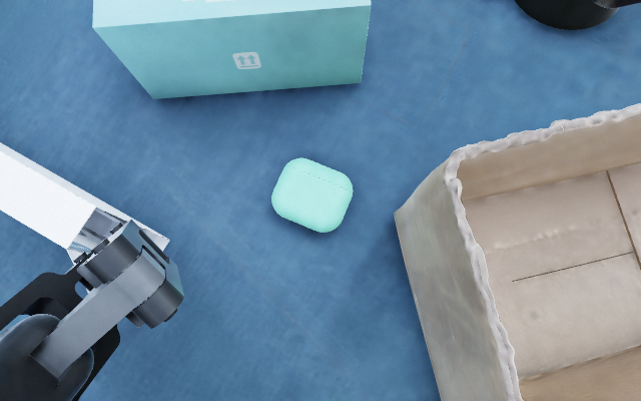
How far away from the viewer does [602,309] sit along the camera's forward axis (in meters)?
0.305

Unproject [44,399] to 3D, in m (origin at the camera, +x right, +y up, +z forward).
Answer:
(-0.060, -0.043, 0.097)

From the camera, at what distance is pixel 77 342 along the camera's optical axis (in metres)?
0.111

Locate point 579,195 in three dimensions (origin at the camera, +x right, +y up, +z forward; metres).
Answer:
(0.188, 0.003, 0.322)

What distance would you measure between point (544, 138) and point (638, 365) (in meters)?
0.183

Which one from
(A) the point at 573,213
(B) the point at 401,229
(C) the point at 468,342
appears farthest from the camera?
(A) the point at 573,213

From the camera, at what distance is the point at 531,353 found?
0.982 ft

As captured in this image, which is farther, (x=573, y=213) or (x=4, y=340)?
(x=573, y=213)

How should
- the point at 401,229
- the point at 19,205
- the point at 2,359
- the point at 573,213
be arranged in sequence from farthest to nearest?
the point at 573,213 > the point at 401,229 > the point at 19,205 > the point at 2,359

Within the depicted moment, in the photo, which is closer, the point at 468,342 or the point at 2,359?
the point at 2,359

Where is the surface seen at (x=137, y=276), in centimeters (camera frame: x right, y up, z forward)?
(-4.7, -1.9, 11.4)

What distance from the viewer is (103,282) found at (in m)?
0.114

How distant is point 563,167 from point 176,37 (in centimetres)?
24.2

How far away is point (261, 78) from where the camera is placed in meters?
0.327

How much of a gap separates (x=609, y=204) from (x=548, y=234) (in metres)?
0.051

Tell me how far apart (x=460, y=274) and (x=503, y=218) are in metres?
0.153

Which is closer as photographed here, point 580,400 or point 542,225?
point 580,400

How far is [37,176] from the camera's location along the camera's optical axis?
22.2 centimetres

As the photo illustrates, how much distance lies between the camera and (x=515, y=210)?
32.0 cm

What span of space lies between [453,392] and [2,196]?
26.0 cm

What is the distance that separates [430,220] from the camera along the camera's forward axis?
208 mm

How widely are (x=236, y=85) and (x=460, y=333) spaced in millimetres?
234

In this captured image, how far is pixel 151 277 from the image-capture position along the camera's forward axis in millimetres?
116
